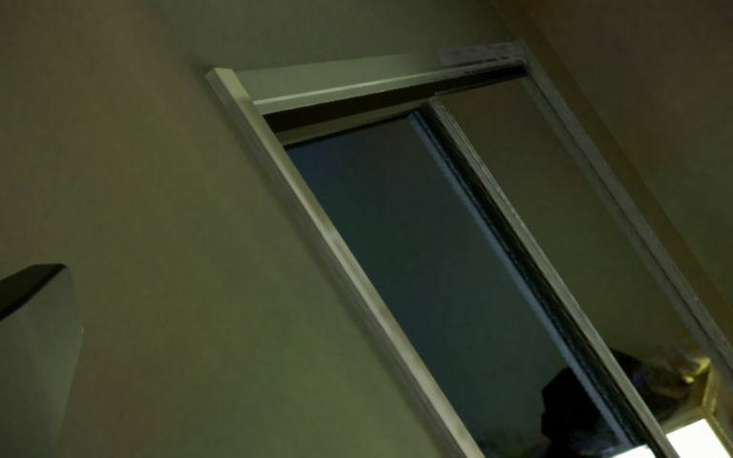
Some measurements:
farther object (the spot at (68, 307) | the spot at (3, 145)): The spot at (3, 145).
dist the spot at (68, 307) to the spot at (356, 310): 1.2 m.
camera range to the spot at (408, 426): 1.2 m.
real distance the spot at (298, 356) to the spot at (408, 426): 0.2 m.
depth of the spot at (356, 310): 1.3 m.
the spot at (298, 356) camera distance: 1.1 m.
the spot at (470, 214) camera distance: 1.9 m.
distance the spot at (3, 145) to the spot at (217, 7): 0.6 m.
